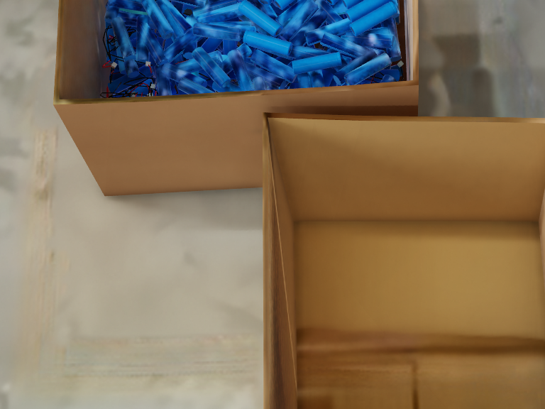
- Depth of point (336, 377) from the viewer? Use metres.
- The depth is 1.5 m.
- Need depth of point (279, 224) from the camera. Use metres.
- Somewhere near 1.4 m.
- Guess how far point (443, 388) is from the lens. Use metres.
- That's 1.5 m.
- Estimate the camera's range to point (429, 282). Use metres.
- Estimated at 1.5 m.
